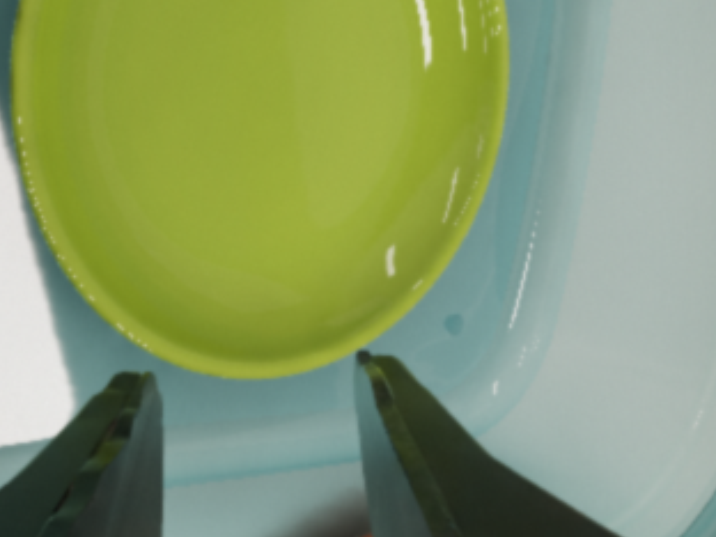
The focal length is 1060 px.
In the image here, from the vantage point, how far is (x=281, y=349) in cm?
28.1

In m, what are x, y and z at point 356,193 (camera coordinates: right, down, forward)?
(-0.001, -0.021, 0.299)

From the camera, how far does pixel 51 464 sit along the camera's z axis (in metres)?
0.103

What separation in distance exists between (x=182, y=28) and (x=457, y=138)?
95 mm

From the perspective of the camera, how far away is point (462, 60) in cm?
30.8

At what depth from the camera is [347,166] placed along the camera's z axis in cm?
29.5

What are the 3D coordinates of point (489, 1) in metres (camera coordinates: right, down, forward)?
(0.037, -0.076, 0.302)

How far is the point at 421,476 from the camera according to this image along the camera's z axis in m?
0.094

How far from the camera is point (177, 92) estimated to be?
256 millimetres

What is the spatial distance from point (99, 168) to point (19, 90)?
3.3 centimetres

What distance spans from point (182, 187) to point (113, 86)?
3.2cm

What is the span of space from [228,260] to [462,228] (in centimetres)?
7.4

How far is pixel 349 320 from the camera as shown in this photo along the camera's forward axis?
0.295 meters

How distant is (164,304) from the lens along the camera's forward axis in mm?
260

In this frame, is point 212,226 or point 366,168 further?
point 366,168
